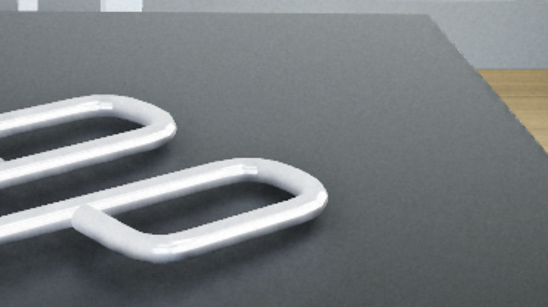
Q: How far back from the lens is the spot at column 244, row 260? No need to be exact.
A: 30 cm
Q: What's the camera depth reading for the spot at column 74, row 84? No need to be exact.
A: 39 cm
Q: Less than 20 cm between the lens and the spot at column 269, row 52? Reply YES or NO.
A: NO
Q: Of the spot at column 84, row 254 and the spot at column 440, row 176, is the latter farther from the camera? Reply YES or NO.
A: YES
